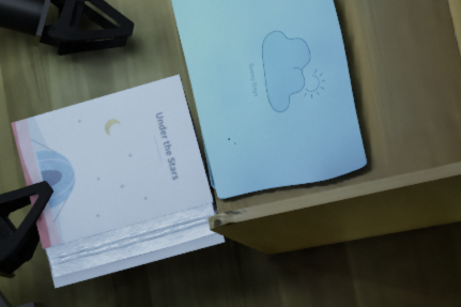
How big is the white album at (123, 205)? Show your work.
Physical size ≈ 17.6 cm
Opposite edges: (94, 98), (139, 265)
Apparent size = √((139 - 94)² + (265 - 98)²) = 173 px
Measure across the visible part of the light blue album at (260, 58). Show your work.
Physical size ≈ 14.9 cm
Opposite edges: (188, 72), (343, 43)
Apparent size = √((343 - 188)² + (72 - 43)²) = 158 px
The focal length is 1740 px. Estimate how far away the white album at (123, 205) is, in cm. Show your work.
Depth = focal length × physical size / apparent size = 1740 × 17.6 / 173 = 177.0 cm
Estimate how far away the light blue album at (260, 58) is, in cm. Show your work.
Depth = focal length × physical size / apparent size = 1740 × 14.9 / 158 = 164.1 cm
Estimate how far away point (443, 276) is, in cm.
190.1
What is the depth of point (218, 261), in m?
1.956
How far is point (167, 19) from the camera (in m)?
2.021
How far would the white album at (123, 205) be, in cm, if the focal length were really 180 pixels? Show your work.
Depth = focal length × physical size / apparent size = 180 × 17.6 / 173 = 18.3 cm
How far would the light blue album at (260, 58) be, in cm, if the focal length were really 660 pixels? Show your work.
Depth = focal length × physical size / apparent size = 660 × 14.9 / 158 = 62.2 cm
